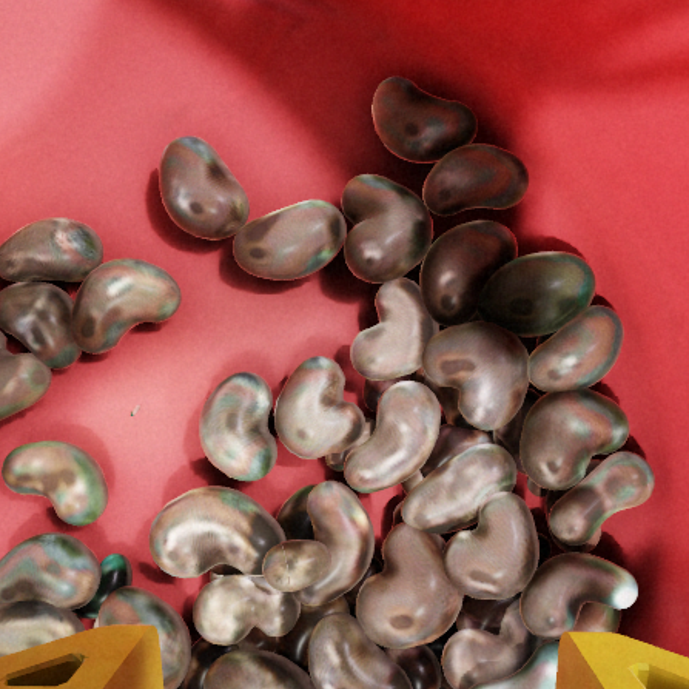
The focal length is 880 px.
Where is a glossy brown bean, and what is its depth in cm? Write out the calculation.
Pixel: (386, 205)
Endpoints: (384, 177), (390, 280)
Span in the image = sqrt((390 - 384)^2 + (280 - 177)^2) = 103 px
Actual span: about 3.0 cm
Depth = focal length * actual span / span in the image = 880 * 3.0 / 103 = 25.6 cm
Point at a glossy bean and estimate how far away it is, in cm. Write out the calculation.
Pixel: (207, 199)
Endpoints: (166, 146), (230, 235)
Span in the image = sqrt((230 - 166)^2 + (235 - 146)^2) = 110 px
Actual span: about 3.2 cm
Depth = focal length * actual span / span in the image = 880 * 3.2 / 110 = 25.6 cm
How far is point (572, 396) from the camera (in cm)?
22.9
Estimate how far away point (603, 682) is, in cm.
7.3
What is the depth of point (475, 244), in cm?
24.1
